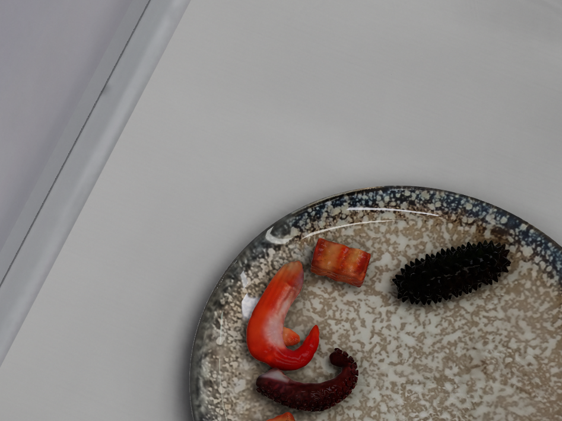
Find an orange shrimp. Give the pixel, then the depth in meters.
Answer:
[268, 316], 1.834 meters

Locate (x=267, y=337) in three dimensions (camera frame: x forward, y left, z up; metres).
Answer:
(1.828, 0.008, -0.080)

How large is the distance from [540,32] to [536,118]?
6.7cm

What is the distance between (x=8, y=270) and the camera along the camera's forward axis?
1.890m

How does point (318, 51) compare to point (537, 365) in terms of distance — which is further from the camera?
point (318, 51)

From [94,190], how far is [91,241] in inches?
1.50

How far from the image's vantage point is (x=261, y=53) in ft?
6.418

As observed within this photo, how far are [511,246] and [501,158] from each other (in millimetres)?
77

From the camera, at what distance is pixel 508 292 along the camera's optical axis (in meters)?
1.861

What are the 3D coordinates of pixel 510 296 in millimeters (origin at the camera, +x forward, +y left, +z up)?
(1860, -146, -55)

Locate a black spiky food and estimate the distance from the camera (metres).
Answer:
[441,275], 1.845 metres

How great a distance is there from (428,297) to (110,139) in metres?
0.247

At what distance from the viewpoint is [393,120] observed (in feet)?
6.345

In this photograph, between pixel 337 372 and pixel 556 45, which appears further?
pixel 556 45

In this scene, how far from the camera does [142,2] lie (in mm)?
1989

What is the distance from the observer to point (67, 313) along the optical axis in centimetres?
186.2

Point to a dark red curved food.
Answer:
(345, 380)

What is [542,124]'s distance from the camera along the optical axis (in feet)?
6.349

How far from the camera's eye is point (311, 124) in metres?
1.932
